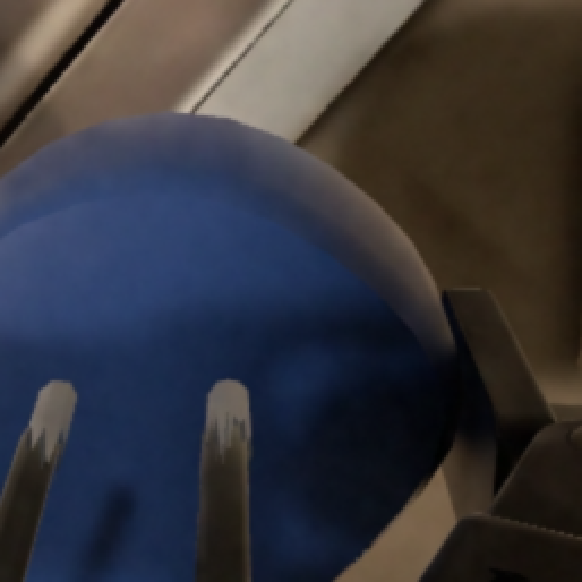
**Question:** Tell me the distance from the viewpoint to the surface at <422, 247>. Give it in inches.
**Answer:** Maybe 10 in.

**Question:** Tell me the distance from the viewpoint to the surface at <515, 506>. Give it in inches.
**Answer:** Maybe 4 in.

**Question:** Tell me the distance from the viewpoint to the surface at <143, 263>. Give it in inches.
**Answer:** Maybe 5 in.

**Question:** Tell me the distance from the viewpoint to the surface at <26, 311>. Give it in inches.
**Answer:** Maybe 5 in.

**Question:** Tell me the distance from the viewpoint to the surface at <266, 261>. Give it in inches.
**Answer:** Maybe 5 in.

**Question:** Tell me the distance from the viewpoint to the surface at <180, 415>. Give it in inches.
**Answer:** Maybe 5 in.

